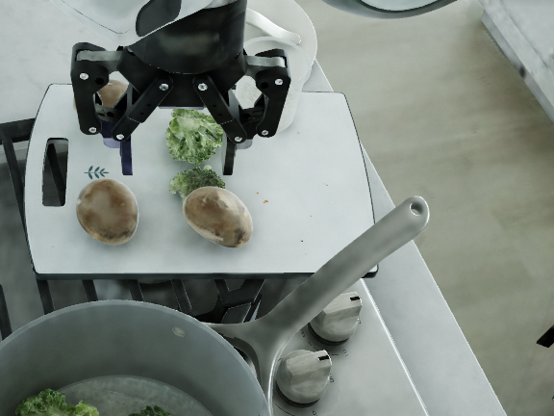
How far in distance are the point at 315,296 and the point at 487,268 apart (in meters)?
1.48

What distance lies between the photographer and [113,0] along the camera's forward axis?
0.45 metres

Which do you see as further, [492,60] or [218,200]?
[492,60]

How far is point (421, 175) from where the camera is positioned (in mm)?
2170

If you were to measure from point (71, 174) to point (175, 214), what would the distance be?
0.10m

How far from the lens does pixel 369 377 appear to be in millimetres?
755

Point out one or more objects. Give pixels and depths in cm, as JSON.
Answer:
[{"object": "brown mushroom", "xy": [109, 214], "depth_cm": 71.4}]

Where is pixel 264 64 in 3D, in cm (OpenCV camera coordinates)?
(-0.8, -9.4, 58.1)

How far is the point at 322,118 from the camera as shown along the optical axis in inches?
34.12

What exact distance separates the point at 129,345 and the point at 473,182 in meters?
1.66

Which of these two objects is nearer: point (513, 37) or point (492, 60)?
point (513, 37)

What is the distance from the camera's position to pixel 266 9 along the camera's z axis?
1017mm

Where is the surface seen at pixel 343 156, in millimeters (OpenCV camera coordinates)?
(64, -49, 841)

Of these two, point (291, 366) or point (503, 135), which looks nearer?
point (291, 366)

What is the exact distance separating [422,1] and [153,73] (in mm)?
224

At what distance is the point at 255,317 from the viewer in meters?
0.78

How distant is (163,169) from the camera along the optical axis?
2.632 ft

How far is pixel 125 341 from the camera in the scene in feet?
2.09
